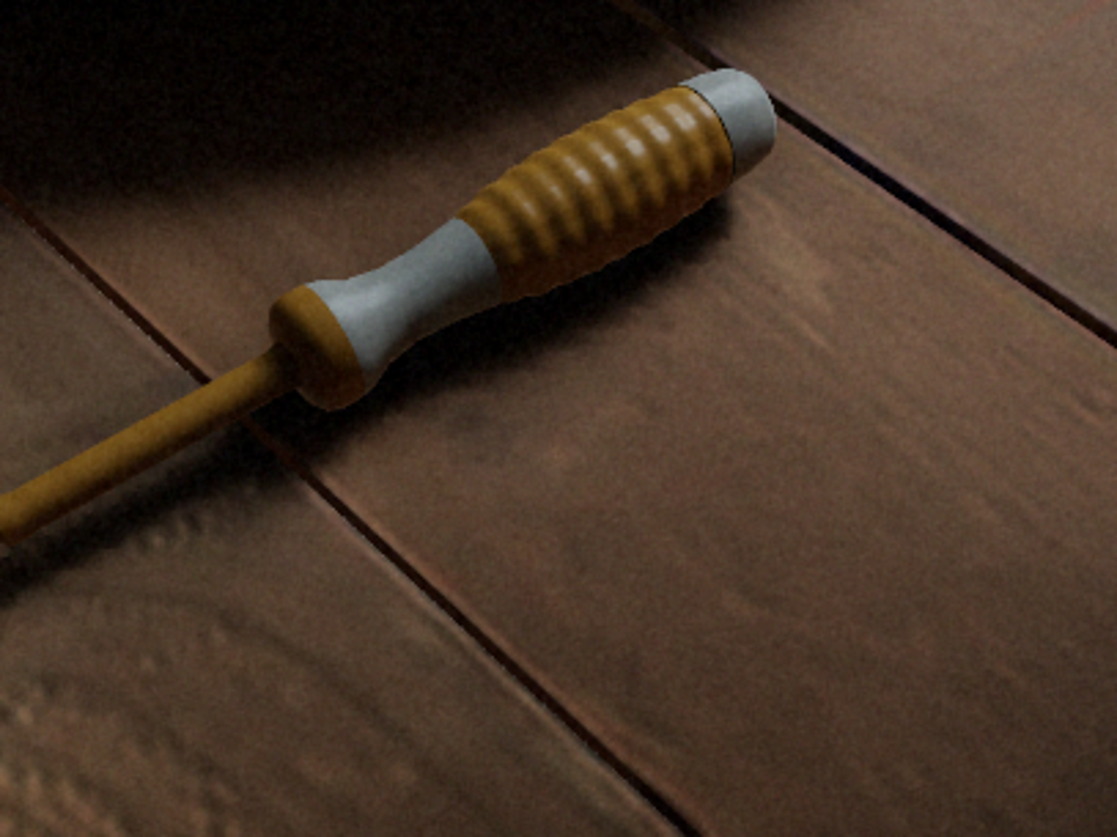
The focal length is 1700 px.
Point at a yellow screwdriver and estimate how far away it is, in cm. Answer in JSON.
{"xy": [517, 220], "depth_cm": 22.1}
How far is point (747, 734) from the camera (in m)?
0.200
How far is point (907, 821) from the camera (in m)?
0.195
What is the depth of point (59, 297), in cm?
23.6
